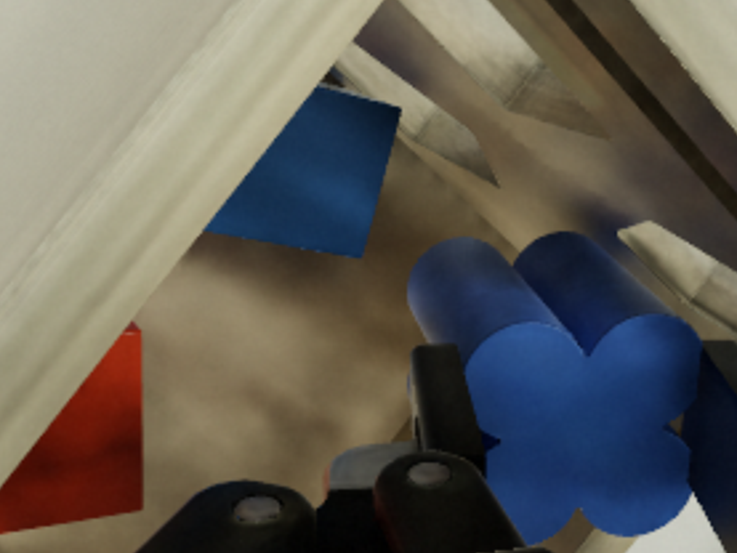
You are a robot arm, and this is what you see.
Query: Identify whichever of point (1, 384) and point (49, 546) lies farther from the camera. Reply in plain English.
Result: Between point (1, 384) and point (49, 546), the more distant from the lens is point (49, 546).
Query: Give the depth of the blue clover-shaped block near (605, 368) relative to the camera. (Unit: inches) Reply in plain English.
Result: Along the camera's viewing axis, the blue clover-shaped block near (605, 368) is 6.4 inches out.
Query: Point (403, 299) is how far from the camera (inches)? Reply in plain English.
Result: From where the picture was taken, point (403, 299) is about 10.1 inches away.
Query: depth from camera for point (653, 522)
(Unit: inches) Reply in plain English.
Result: The distance from the camera to point (653, 522) is 6.8 inches.
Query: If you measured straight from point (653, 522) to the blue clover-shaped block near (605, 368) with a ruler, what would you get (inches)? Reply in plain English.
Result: The Euclidean distance from point (653, 522) to the blue clover-shaped block near (605, 368) measures 1.1 inches.
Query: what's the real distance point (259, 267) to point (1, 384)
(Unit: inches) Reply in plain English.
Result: Between point (259, 267) and point (1, 384), the distance is 5.9 inches.
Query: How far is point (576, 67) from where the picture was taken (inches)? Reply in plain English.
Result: The distance between the lens and point (576, 67) is 5.2 inches.
